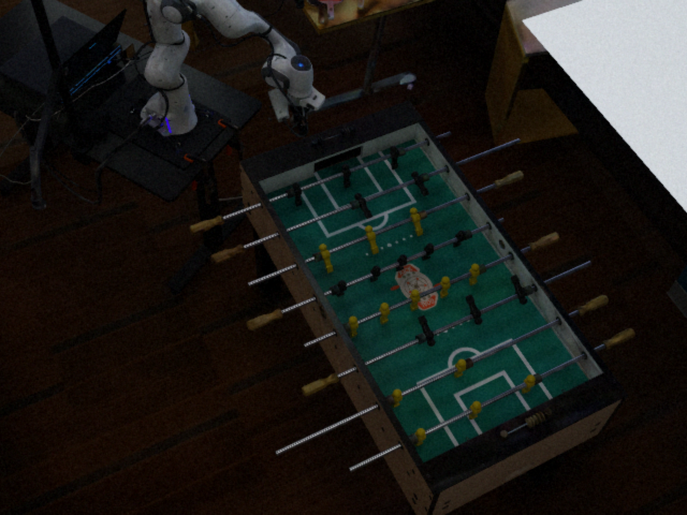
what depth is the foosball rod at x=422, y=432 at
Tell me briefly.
2.80 meters or so.
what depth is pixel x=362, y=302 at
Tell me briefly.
3.18 meters or so.
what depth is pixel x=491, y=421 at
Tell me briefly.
2.95 meters or so.
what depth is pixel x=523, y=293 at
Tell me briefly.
3.12 meters or so.
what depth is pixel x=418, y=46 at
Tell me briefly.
4.97 meters or so.
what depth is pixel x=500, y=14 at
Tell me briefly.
4.78 meters or so.
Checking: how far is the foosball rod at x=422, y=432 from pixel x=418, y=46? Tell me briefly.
Somewhere around 2.77 meters.
